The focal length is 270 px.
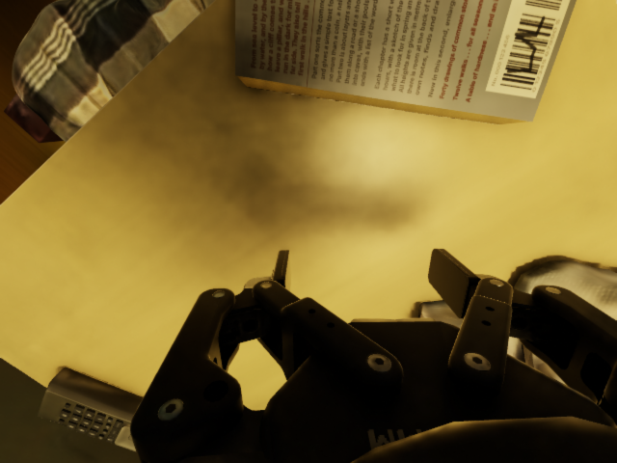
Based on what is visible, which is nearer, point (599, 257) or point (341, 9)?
point (341, 9)

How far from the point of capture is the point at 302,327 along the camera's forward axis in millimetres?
84

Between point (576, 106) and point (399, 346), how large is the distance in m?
0.21

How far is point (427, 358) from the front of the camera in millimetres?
78

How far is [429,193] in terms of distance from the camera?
201 millimetres

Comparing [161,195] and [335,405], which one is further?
[161,195]

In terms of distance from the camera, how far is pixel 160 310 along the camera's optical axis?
0.24 metres

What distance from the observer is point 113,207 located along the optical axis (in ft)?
0.67

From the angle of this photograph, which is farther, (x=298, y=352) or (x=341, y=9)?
(x=341, y=9)

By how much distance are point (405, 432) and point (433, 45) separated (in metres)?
0.17

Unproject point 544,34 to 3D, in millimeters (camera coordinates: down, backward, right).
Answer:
(-102, -140, 122)

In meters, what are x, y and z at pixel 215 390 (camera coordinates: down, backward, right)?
(0.041, -0.069, -0.024)

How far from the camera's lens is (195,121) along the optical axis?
18.1 centimetres

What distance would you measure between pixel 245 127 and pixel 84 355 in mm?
266

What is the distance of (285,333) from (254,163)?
13.2 cm

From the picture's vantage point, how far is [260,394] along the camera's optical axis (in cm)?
28.0

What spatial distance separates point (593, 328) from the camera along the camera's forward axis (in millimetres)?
87

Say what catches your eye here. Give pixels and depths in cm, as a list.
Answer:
- black remote control (75, 409): 24.9 cm
